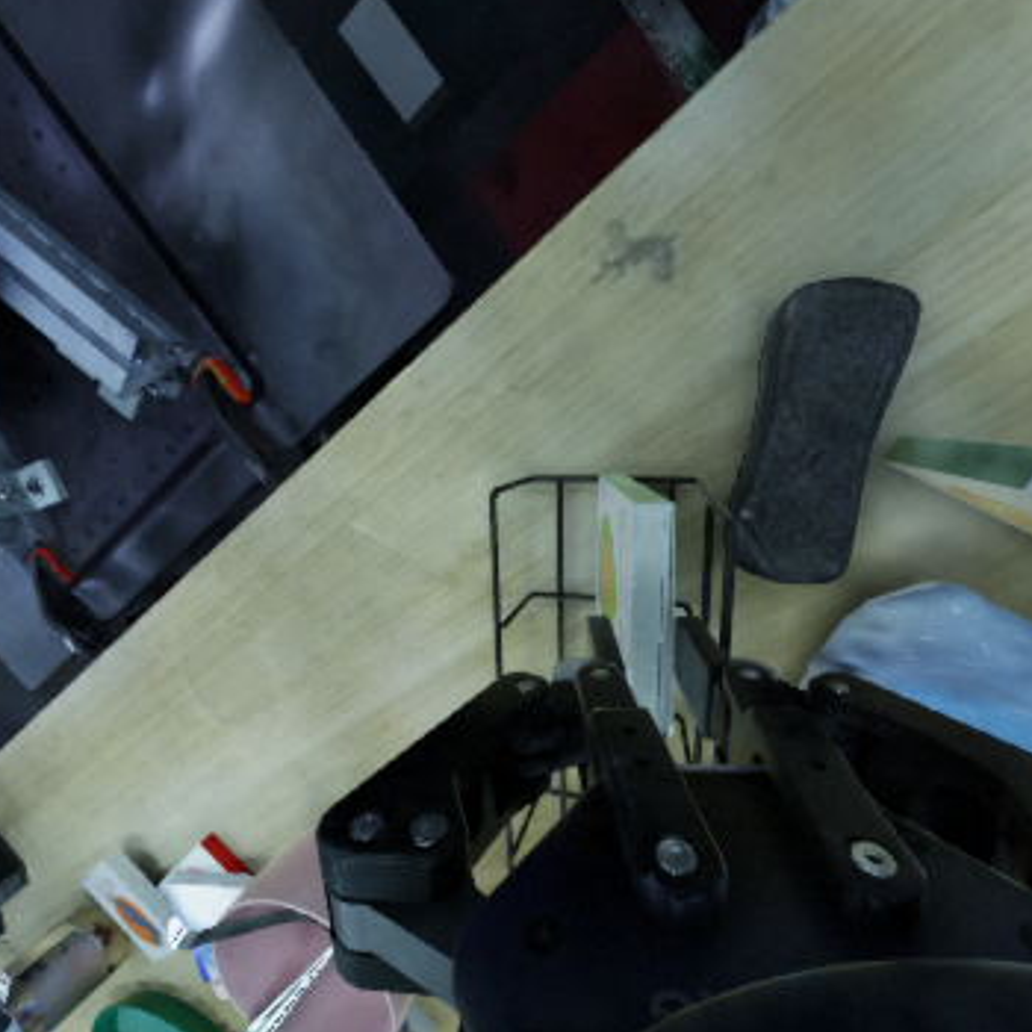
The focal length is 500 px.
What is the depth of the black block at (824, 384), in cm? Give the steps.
True span ≈ 12.6 cm
Edge pixels: (768, 580), (856, 277)
Span in pixels = √((856 - 768)² + (580 - 277)²) = 316 px
Depth = focal length · true span / span in pixels = 500 · 12.6 / 316 = 19.9 cm
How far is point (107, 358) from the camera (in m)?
0.321
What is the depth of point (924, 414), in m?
0.224
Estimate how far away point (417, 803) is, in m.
0.081
